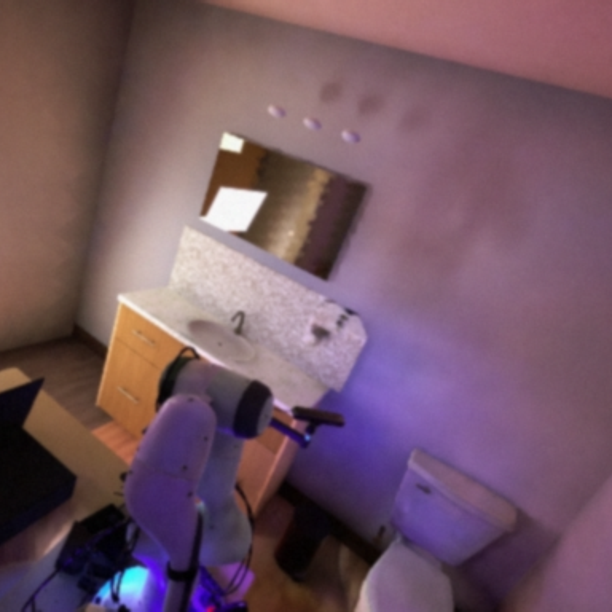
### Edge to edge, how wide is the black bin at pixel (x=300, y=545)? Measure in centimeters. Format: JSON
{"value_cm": 20}

